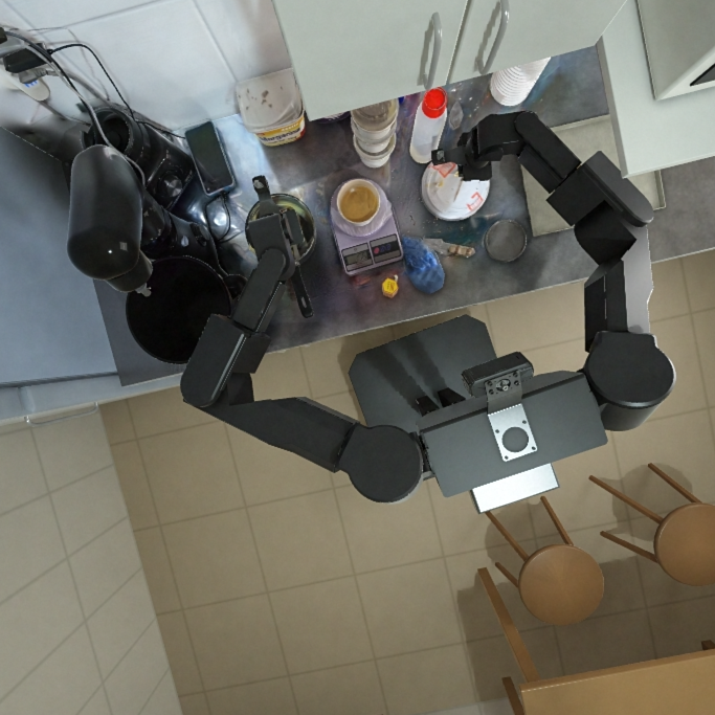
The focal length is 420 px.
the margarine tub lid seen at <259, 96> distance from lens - 989mm
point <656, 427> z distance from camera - 1932mm
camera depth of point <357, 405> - 1997mm
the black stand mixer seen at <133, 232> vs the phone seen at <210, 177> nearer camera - the black stand mixer
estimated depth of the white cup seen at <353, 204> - 1028mm
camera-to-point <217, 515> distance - 2046mm
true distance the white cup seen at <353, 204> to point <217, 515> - 1691mm
